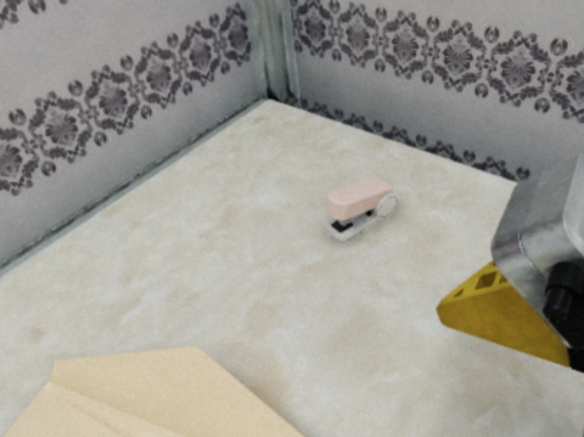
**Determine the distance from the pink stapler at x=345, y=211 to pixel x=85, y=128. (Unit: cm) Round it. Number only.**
28

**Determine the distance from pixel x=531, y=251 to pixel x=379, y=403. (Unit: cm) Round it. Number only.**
21

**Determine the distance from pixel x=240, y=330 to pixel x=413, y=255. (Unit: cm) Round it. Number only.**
15

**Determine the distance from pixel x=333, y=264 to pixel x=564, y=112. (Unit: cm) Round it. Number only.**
26

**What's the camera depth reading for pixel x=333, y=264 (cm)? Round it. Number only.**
40

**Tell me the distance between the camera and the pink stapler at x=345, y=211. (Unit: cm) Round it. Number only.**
39

